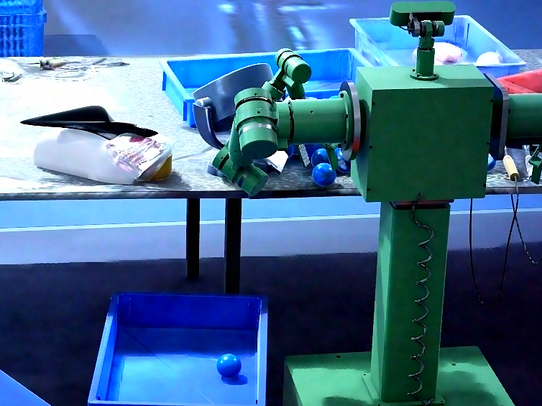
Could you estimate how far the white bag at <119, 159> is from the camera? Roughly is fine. 4.4 meters
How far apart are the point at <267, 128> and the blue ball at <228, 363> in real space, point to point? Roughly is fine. 0.7 meters
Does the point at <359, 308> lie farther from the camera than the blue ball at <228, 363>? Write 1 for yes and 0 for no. 1
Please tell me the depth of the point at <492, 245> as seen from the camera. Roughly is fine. 6.0 meters
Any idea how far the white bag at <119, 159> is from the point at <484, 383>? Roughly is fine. 1.1 meters
